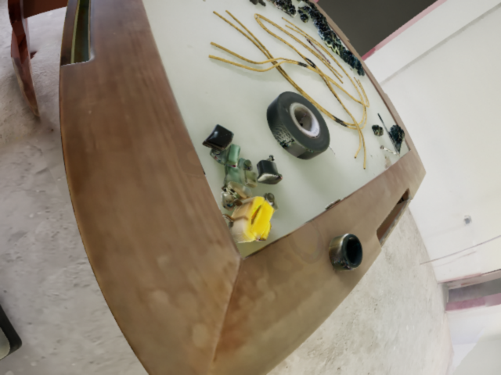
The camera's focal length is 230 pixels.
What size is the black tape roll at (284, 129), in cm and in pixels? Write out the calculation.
Physical span ≈ 7.1 cm
Edges: (274, 99), (321, 153)
Span in the image = √((321 − 274)² + (153 − 99)²) = 72 px
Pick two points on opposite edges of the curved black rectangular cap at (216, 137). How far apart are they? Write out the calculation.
Physical span ≈ 1.7 cm
Edges: (210, 133), (227, 146)
Span in the image = √((227 − 210)² + (146 − 133)²) = 21 px
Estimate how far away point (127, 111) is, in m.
0.139
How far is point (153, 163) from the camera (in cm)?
13.8
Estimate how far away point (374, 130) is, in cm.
37.8
